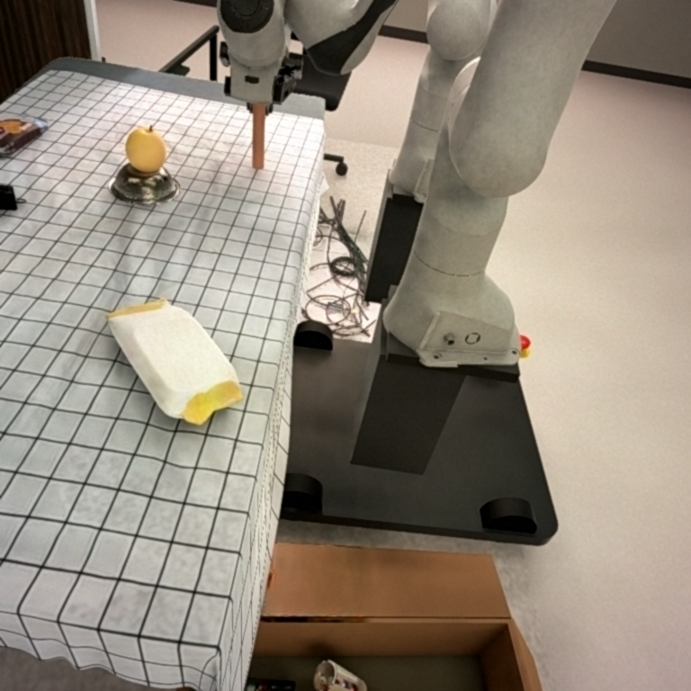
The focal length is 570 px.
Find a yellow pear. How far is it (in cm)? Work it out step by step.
Pixel: (145, 144)
Edges: (125, 154), (165, 145)
Span in the image = √((165 - 125)² + (154 - 145)²) = 41 px
Real span ≈ 7.3 cm
Distance = focal length × real span / span in the image = 570 × 7.3 / 41 = 101.5 cm
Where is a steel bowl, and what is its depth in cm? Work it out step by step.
Pixel: (138, 181)
Edges: (110, 181), (180, 189)
Span in the image = √((180 - 110)² + (189 - 181)²) = 70 px
Real span ≈ 13.3 cm
Distance = focal length × real span / span in the image = 570 × 13.3 / 70 = 108.3 cm
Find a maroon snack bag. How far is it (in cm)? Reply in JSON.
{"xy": [22, 123], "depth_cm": 115.5}
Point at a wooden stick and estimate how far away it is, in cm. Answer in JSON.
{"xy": [259, 136], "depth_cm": 116.1}
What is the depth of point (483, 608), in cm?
82.9
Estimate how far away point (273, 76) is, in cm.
86.2
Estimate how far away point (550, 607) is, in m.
1.301
